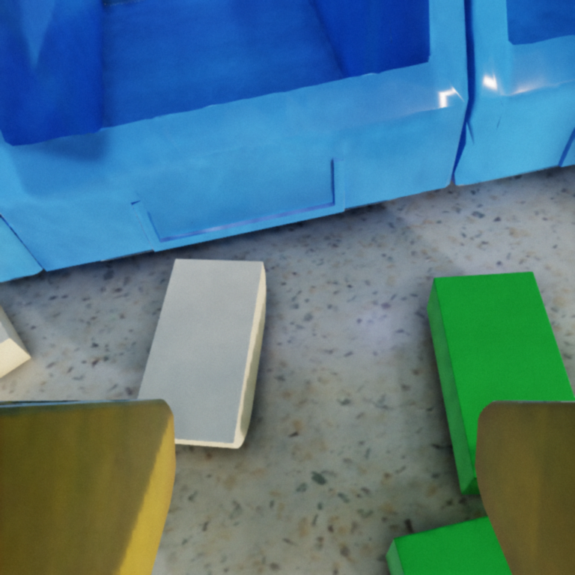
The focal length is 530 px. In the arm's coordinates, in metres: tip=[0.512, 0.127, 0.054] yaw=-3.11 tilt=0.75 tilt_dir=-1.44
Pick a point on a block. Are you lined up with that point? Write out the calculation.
Block: at (214, 326)
Spot straight below the gripper: (333, 536)
Gap right in the image ≈ -0.035 m
Gap up in the image ≈ 0.059 m
Image right, in the arm's axes = (cos(yaw), sin(yaw)) = (cos(-3.11), sin(-3.11)) = (-1.000, -0.032)
Image up, in the arm's axes = (-sin(yaw), cos(yaw)) = (0.032, -1.000)
Move = gap right × image right + gap up × image up = -0.035 × (-1.000, -0.032) + 0.059 × (0.032, -1.000) = (0.037, -0.058) m
Goal = tip + move = (0.512, 0.127) + (0.037, -0.058) = (0.549, 0.069) m
Length of the move = √(0.037² + (-0.058)²) = 0.069 m
Lined up (within 0.02 m)? 0.069 ≥ 0.02, so no
